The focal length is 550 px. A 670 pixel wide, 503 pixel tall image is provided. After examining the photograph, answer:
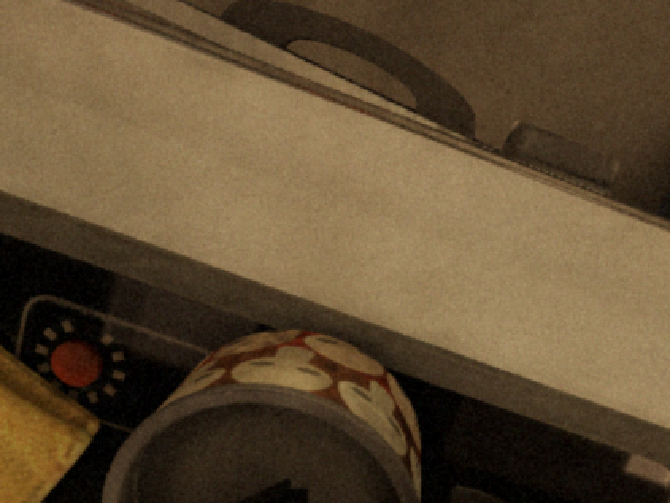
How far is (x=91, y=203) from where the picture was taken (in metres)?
0.140

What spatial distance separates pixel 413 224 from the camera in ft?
0.421

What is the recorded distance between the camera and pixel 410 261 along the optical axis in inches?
5.14

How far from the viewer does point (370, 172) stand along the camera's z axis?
127mm

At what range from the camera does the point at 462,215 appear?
0.413 ft

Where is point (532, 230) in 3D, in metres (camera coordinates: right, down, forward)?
(0.047, -0.005, 0.124)

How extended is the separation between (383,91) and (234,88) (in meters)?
0.681

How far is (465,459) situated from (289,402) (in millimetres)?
58

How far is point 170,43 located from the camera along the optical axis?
0.419ft

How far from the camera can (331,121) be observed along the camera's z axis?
0.126 meters

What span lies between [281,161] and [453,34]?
69.4 centimetres

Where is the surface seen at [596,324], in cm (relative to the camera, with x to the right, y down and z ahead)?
(6.5, 1.8, 12.7)

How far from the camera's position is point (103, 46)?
0.428ft

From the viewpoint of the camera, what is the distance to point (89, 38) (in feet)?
0.428

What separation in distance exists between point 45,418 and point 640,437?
0.474 feet

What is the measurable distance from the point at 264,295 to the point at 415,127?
67 millimetres

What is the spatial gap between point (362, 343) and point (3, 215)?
0.087 meters

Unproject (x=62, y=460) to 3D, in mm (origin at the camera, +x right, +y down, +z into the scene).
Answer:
(-62, 49, 138)
